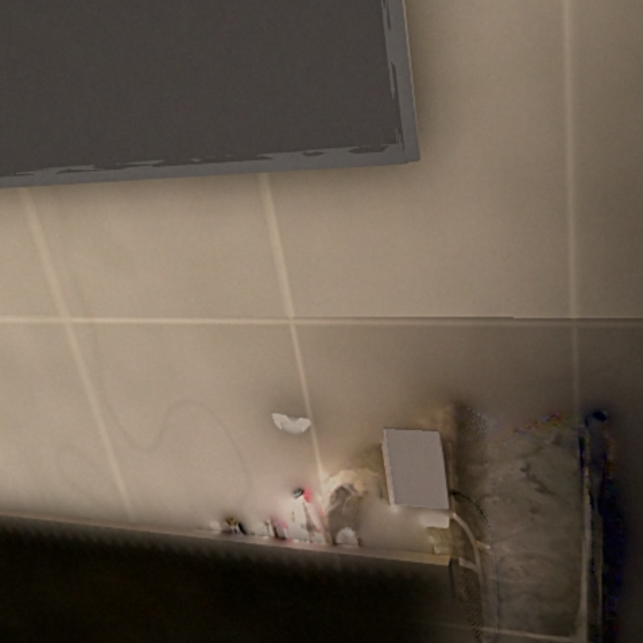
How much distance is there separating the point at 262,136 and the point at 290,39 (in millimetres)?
102

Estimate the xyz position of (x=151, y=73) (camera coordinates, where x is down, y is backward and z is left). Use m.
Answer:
(-0.254, -0.977, 0.176)

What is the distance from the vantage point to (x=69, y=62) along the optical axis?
100.5cm

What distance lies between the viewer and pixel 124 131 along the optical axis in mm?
1019

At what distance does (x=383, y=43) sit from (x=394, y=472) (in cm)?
49.5

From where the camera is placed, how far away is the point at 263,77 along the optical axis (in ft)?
3.070

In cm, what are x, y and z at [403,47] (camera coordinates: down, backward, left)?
(-25.1, -87.5, -7.6)

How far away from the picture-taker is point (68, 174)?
3.512 feet

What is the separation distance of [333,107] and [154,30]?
0.200 metres

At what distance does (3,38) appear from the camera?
102.1 centimetres

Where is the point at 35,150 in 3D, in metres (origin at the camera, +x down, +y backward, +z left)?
(-0.194, -1.071, 0.328)

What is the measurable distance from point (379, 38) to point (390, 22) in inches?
0.69

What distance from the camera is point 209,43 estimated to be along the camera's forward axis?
37.02 inches

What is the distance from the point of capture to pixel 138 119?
100.6cm

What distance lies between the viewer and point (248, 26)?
3.013 feet

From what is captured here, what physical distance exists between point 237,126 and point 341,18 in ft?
0.516

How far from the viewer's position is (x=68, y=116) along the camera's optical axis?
3.398 feet

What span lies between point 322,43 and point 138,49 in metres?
0.202
